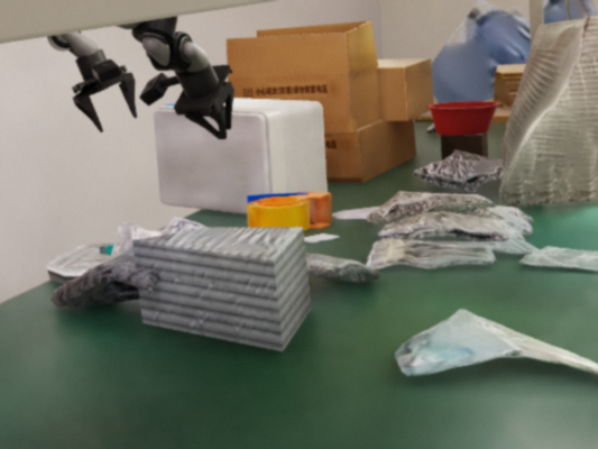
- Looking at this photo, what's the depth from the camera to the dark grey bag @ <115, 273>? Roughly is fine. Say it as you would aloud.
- six feet
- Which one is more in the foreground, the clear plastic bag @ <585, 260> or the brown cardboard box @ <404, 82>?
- the clear plastic bag
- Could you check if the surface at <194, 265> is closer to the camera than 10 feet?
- yes
